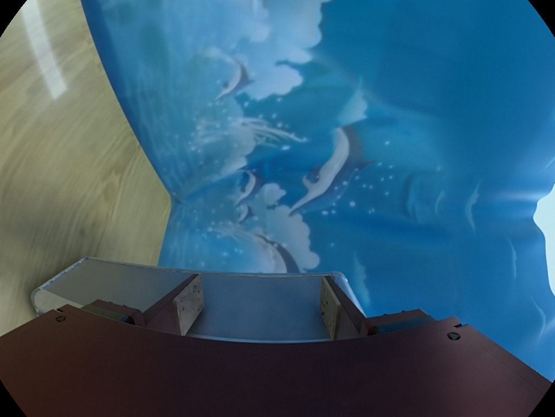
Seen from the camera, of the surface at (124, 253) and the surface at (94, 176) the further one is the surface at (124, 253).
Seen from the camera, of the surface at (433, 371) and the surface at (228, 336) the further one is the surface at (228, 336).
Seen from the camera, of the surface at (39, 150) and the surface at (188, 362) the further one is the surface at (39, 150).
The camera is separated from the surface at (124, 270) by seventeen centimetres.
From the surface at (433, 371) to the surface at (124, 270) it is twenty-three centimetres.
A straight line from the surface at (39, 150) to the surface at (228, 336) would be twenty-four centimetres long.
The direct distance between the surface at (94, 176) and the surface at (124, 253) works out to thirteen centimetres.
